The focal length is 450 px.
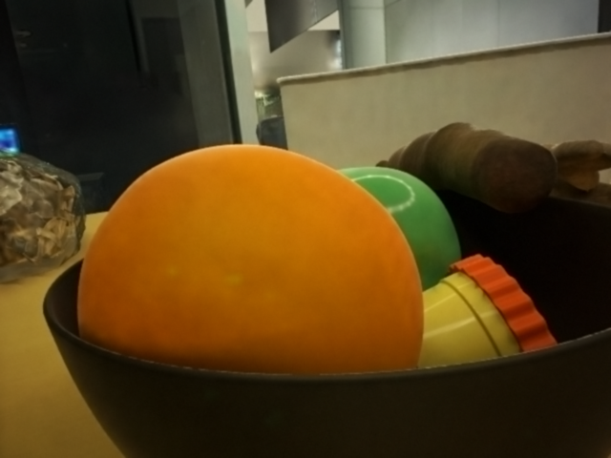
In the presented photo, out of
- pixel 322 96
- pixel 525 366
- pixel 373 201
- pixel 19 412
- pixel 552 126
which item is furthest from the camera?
pixel 322 96

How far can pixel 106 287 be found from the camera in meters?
0.08

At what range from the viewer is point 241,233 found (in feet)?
0.24

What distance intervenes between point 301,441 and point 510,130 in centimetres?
47.9

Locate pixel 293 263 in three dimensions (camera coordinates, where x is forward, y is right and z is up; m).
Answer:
(0.072, -0.002, -0.006)

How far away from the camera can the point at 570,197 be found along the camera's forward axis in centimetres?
29.6

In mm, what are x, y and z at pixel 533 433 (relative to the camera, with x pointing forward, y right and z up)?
(67, 34, -30)

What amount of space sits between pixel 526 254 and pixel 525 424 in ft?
0.41

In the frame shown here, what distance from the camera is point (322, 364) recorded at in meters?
0.07

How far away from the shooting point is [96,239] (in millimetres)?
86

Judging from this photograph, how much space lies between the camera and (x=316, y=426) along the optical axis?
0.209 ft

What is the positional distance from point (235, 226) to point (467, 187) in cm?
12.1

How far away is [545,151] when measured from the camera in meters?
0.15

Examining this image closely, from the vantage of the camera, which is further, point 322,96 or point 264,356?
point 322,96

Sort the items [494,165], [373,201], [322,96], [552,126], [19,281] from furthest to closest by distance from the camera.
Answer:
[322,96] > [552,126] > [19,281] > [494,165] > [373,201]

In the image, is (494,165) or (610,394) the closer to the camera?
(610,394)

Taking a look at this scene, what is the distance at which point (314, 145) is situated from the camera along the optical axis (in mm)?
586

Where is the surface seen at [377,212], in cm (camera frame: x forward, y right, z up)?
(8.8, 1.4, 0.3)

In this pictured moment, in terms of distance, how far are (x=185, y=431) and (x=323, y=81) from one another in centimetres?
53.0

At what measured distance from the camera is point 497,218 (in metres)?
0.19

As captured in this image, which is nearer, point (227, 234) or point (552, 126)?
point (227, 234)

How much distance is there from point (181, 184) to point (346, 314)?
3.6cm
